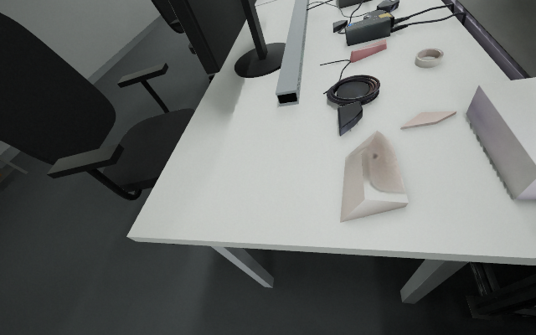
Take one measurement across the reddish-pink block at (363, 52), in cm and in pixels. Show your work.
Physical span: about 9.8 cm
Edges: (350, 57), (386, 44)
Apparent span = sqrt((386 - 350)^2 + (57 - 44)^2) = 38 px
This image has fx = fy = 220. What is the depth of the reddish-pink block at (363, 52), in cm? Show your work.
Depth = focal length * physical span / apparent span = 220 * 9.8 / 38 = 56.7 cm
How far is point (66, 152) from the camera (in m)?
0.909
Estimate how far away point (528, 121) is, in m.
0.287
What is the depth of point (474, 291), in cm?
79.8
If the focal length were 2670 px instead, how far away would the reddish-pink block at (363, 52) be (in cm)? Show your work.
Depth = focal length * physical span / apparent span = 2670 * 9.8 / 38 = 688.6 cm
